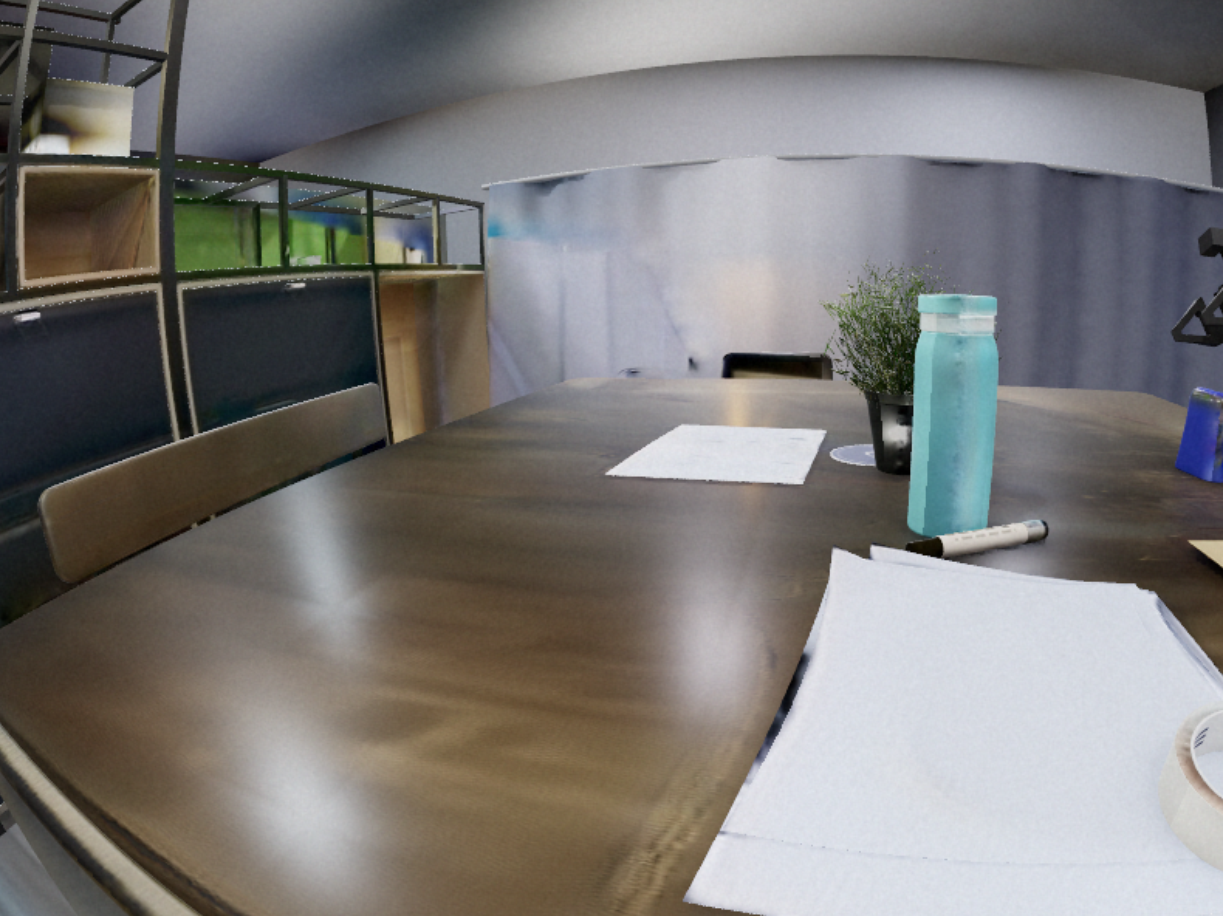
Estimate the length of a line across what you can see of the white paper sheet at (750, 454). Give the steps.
Real size: about 22.2 cm
Edge pixels: (639, 450), (813, 457)
Size in pixels = sqrt((813 - 639)^2 + (457 - 450)^2) = 174 px
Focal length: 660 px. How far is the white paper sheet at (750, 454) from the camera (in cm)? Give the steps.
Distance = focal length * real size / size in pixels = 660 * 22.2 / 174 = 84.2 cm
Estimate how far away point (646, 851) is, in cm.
21.9
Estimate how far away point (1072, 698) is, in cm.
27.7
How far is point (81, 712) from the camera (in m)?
0.251
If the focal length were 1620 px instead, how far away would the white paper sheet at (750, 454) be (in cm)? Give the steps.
Distance = focal length * real size / size in pixels = 1620 * 22.2 / 174 = 206.7 cm
